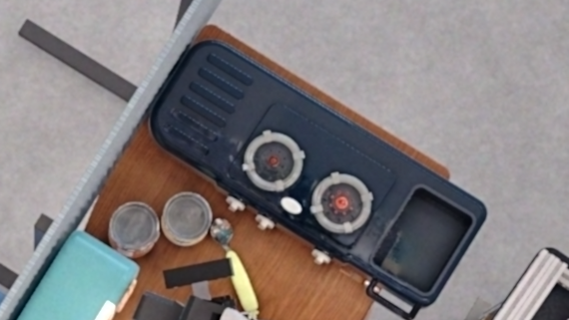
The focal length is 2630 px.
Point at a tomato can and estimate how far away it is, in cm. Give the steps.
Pixel: (137, 226)
Edge pixels: (109, 230), (158, 230)
Size in pixels = 158 − 109 = 49 px
True size ≈ 6.8 cm
Depth = focal length × true size ÷ size in pixels = 2630 × 6.8 ÷ 49 = 365.0 cm
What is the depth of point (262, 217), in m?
3.619
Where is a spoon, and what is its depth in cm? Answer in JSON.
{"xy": [224, 230], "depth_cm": 364.9}
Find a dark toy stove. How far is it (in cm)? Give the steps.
Pixel: (285, 166)
Edge pixels: (164, 86), (455, 268)
Size in pixels = √((455 − 164)² + (268 − 86)²) = 343 px
True size ≈ 47.2 cm
Depth = focal length × true size ÷ size in pixels = 2630 × 47.2 ÷ 343 = 361.9 cm
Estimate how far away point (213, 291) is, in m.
3.647
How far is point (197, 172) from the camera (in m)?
3.649
